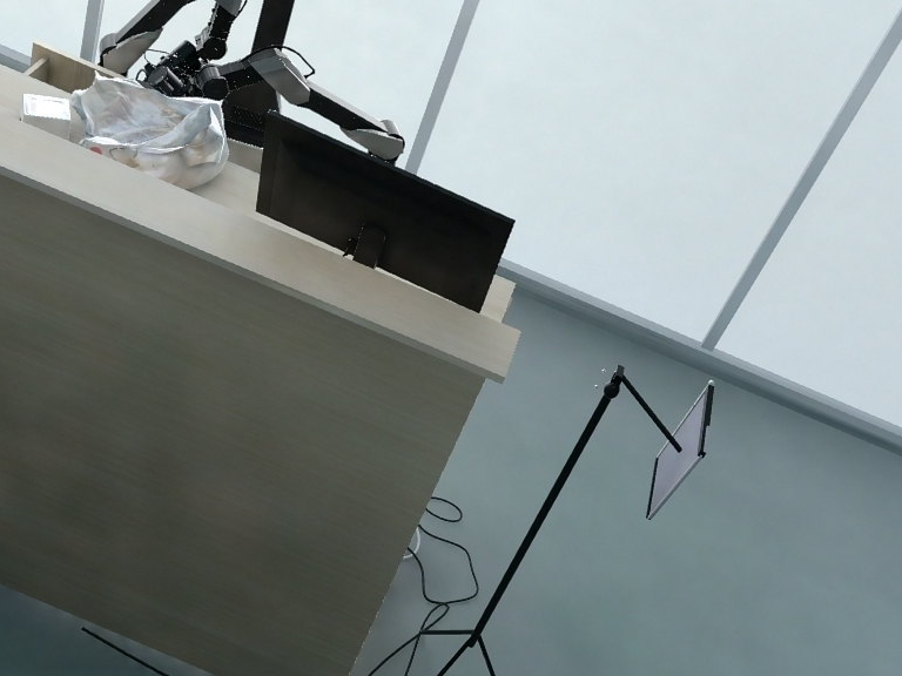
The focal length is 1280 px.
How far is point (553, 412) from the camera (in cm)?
415.1
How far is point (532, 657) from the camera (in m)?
3.391
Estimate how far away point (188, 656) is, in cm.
303.9
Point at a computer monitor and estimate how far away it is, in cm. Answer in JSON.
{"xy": [376, 193], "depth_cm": 238.8}
